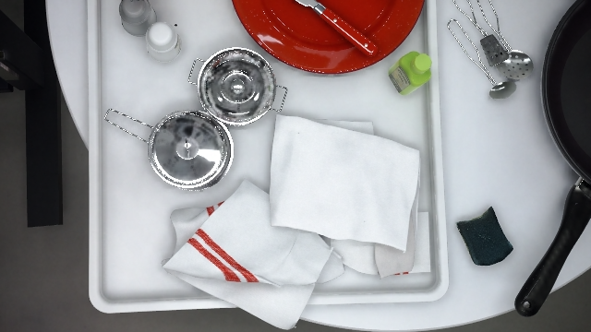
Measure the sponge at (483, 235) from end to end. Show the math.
True size ≈ 6.4 cm
Opposite edges: (475, 217), (496, 262)
Apparent size = √((496 − 475)² + (262 − 217)²) = 50 px
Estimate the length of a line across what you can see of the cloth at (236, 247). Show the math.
True size ≈ 19.3 cm
Opposite edges: (186, 207), (306, 304)
Apparent size = √((306 − 186)² + (304 − 207)²) = 154 px
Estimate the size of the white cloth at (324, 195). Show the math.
True size ≈ 19.2 cm
Opposite edges: (269, 191), (418, 204)
Apparent size = √((418 − 269)² + (204 − 191)²) = 150 px
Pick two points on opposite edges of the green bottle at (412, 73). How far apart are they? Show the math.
True size ≈ 4.3 cm
Opposite edges: (401, 56), (421, 85)
Apparent size = √((421 − 401)² + (85 − 56)²) = 35 px
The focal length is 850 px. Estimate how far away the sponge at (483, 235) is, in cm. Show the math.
Depth = focal length × true size ÷ apparent size = 850 × 6.4 ÷ 50 = 108.8 cm
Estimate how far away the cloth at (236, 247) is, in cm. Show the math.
Depth = focal length × true size ÷ apparent size = 850 × 19.3 ÷ 154 = 106.5 cm
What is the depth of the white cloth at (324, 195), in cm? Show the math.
Depth = focal length × true size ÷ apparent size = 850 × 19.2 ÷ 150 = 108.8 cm
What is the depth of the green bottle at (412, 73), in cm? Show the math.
Depth = focal length × true size ÷ apparent size = 850 × 4.3 ÷ 35 = 104.4 cm
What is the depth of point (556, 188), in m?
1.13
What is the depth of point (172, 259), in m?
1.03
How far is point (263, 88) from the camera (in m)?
1.06
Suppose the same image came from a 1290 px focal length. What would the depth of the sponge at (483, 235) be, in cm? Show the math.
Depth = focal length × true size ÷ apparent size = 1290 × 6.4 ÷ 50 = 165.1 cm
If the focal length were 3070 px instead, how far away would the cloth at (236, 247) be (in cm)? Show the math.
Depth = focal length × true size ÷ apparent size = 3070 × 19.3 ÷ 154 = 384.7 cm
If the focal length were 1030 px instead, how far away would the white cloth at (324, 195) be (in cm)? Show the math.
Depth = focal length × true size ÷ apparent size = 1030 × 19.2 ÷ 150 = 131.8 cm
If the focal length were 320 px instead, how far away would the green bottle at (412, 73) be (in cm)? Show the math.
Depth = focal length × true size ÷ apparent size = 320 × 4.3 ÷ 35 = 39.3 cm
